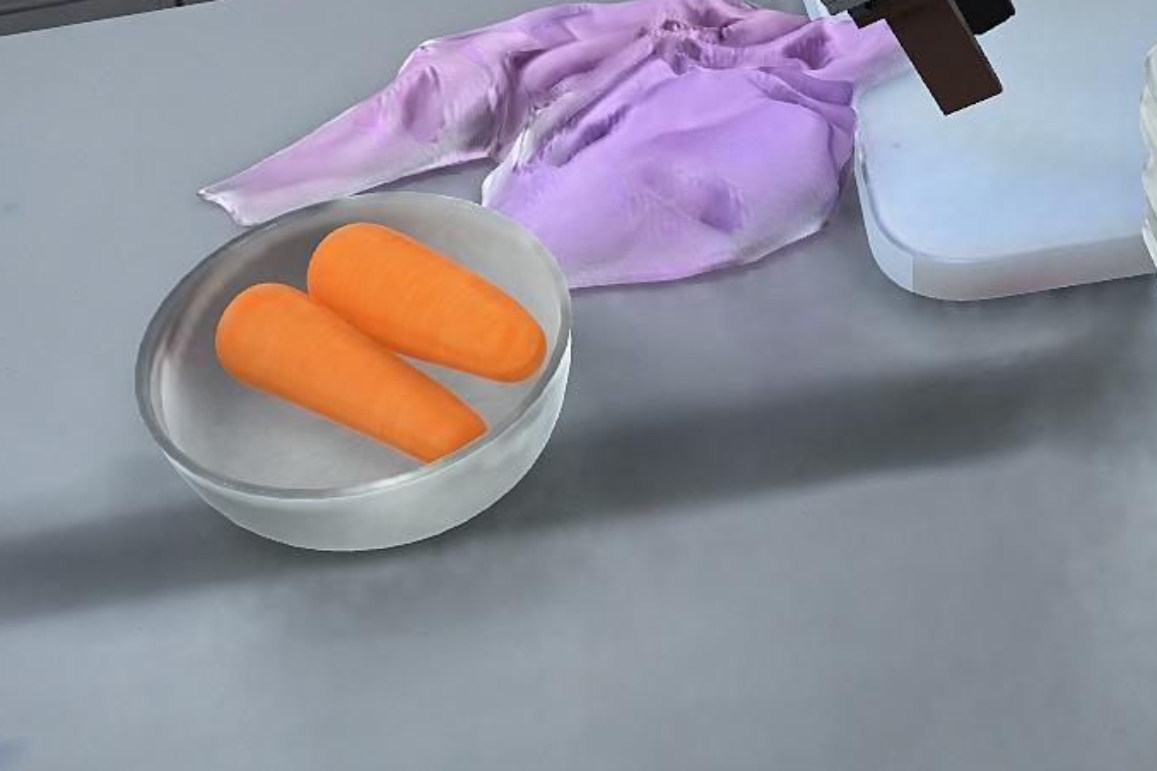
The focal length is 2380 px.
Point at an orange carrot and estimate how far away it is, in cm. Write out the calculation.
Location: (491, 330)
Opposite edges: (402, 355), (454, 261)
Span in pixels = √((454 - 402)² + (355 - 261)²) = 107 px
Actual span ≈ 4.6 cm
Distance = focal length × actual span / span in pixels = 2380 × 4.6 / 107 = 102.3 cm
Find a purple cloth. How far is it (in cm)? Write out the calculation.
Location: (710, 101)
Opposite edges: (201, 197), (856, 109)
Span in pixels = √((856 - 201)² + (197 - 109)²) = 661 px
Actual span ≈ 33.5 cm
Distance = focal length × actual span / span in pixels = 2380 × 33.5 / 661 = 120.6 cm
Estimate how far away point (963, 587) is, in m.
0.96
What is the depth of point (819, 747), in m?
0.90
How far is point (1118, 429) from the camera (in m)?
1.02
